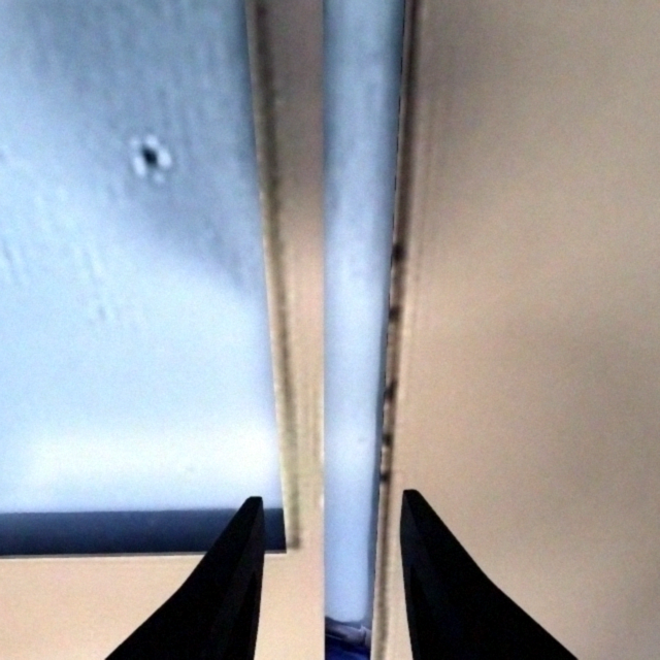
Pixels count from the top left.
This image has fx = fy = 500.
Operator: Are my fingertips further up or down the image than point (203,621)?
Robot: In the image, the fingertips appear further up.
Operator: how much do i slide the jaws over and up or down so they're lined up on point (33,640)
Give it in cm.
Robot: About 11.8 centimeters left and 11.1 centimeters down.
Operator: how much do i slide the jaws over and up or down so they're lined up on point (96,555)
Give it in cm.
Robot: About 8.4 centimeters left and 6.5 centimeters down.
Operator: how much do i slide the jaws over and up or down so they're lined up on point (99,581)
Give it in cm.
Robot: About 8.5 centimeters left and 7.7 centimeters down.
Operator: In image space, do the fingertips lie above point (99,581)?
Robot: Yes.
